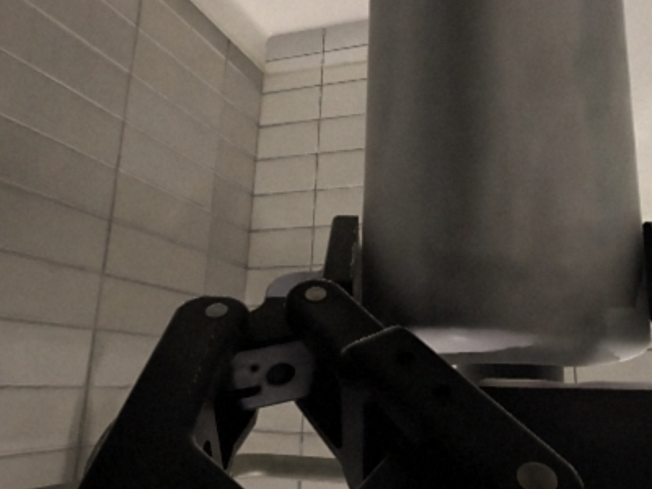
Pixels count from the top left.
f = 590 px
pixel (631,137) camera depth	15 centimeters
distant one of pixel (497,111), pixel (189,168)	Pixel (189,168)
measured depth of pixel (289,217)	115 centimeters
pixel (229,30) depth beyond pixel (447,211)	101 centimeters
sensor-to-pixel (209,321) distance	11 centimeters
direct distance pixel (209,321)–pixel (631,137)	12 centimeters
